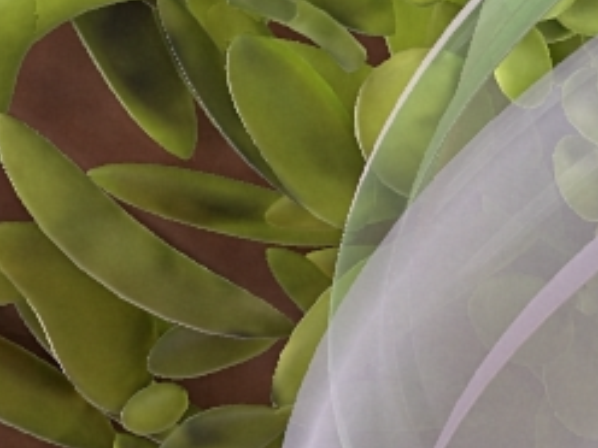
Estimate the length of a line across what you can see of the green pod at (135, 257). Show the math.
Physical size ≈ 3.7 cm
Endpoints: (0, 157), (246, 339)
Size in the image = sqrt((246 - 0)^2 + (339 - 157)^2) = 306 px
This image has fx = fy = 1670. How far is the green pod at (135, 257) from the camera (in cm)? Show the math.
Distance = focal length * physical size / size in the image = 1670 * 3.7 / 306 = 20.2 cm
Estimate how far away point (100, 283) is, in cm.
20.2
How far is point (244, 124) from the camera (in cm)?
18.8
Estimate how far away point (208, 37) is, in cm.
18.8
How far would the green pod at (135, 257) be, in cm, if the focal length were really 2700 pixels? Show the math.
Distance = focal length * physical size / size in the image = 2700 * 3.7 / 306 = 32.6 cm
